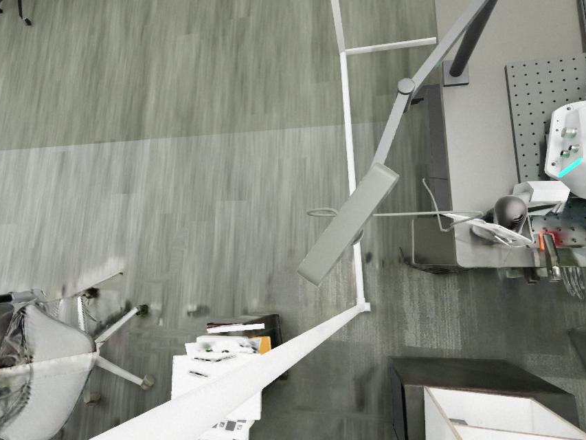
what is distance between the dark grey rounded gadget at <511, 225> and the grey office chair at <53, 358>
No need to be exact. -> 1.7 m.
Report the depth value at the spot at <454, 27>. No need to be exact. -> 0.6 m.
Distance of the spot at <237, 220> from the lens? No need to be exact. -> 1.9 m.
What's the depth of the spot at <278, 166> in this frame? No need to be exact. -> 1.9 m.
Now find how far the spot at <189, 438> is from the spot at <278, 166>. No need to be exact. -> 1.7 m.
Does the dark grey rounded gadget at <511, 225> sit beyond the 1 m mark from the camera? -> Nope.
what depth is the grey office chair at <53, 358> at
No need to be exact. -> 1.4 m.
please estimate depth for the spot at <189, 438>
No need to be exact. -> 0.2 m.
